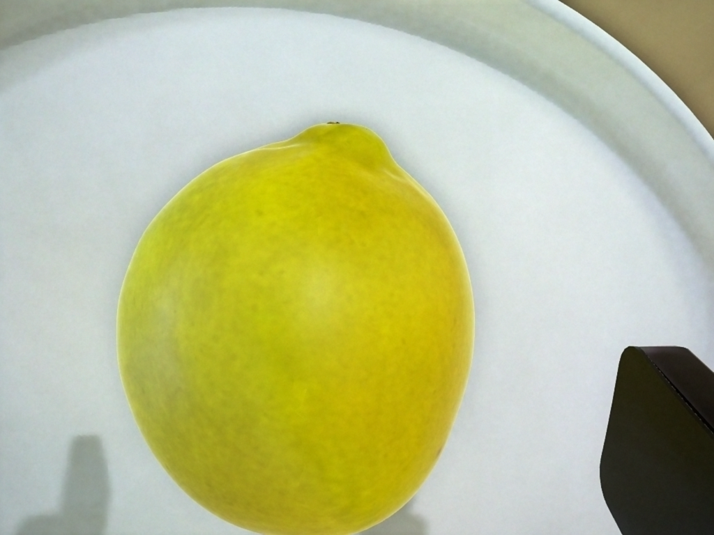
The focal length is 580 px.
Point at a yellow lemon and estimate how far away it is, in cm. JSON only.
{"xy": [303, 288], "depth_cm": 8.3}
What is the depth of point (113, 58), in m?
0.126
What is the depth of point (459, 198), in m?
0.138
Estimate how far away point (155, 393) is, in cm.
9.4
